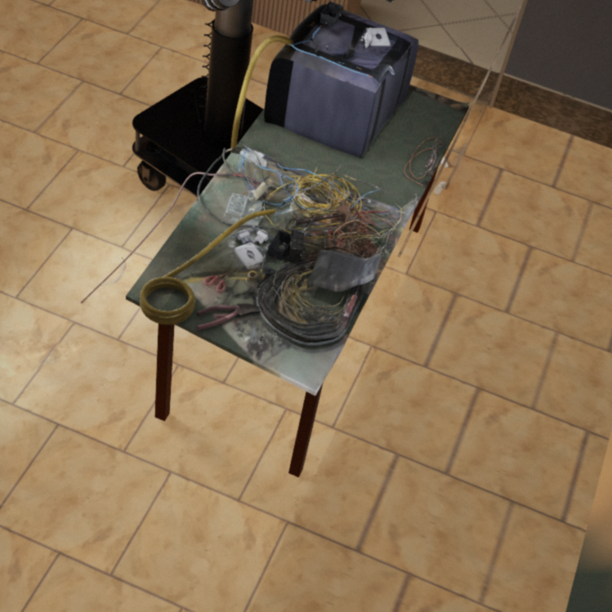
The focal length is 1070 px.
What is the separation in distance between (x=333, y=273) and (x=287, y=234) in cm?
26.1

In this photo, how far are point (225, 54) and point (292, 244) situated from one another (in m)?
1.003

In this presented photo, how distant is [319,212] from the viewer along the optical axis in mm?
4067

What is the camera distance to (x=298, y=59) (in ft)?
13.593

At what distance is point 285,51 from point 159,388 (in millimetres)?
1391

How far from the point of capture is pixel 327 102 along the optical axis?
419.7cm

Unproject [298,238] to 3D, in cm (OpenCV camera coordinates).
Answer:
(-2.7, -24.7, 389.7)

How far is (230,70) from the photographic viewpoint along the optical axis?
4.446 meters

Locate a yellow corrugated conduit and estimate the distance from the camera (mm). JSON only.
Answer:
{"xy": [238, 116], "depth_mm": 4317}

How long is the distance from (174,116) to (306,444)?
5.630 feet

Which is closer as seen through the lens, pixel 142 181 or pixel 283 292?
pixel 283 292

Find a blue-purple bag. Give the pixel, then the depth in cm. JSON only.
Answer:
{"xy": [300, 107], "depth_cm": 427.1}

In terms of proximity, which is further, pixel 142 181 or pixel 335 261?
pixel 142 181

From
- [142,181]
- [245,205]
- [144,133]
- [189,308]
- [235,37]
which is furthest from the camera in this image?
[142,181]

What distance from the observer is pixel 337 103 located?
4.179 meters

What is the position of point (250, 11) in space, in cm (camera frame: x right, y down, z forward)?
(-22.2, -117.9, 428.4)

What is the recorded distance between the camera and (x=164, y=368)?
3.999 m

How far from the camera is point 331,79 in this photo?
4.120 meters

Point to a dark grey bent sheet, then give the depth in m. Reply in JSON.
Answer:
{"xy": [331, 273], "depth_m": 3.812}

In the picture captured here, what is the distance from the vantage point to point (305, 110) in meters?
4.271
